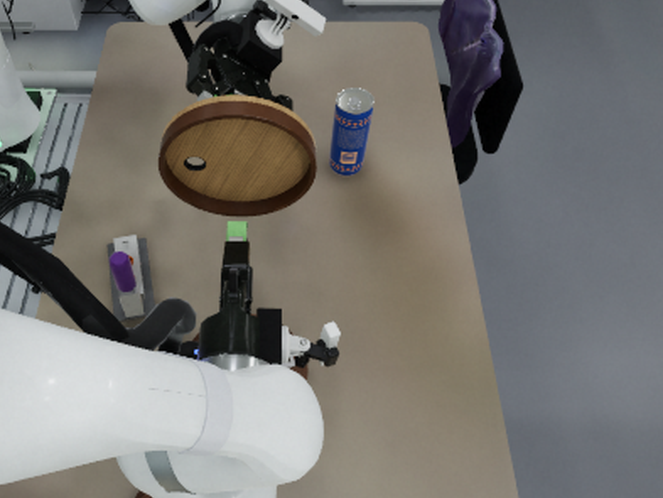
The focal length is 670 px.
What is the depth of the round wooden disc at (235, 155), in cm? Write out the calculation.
True size ~ 17.0 cm
Edges: (158, 155), (315, 155)
Apparent size = 315 - 158 = 157 px
Distance = focal length * true size / apparent size = 670 * 17.0 / 157 = 72.5 cm
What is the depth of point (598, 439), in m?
1.654
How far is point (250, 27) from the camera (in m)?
0.797
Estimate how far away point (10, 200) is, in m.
1.170
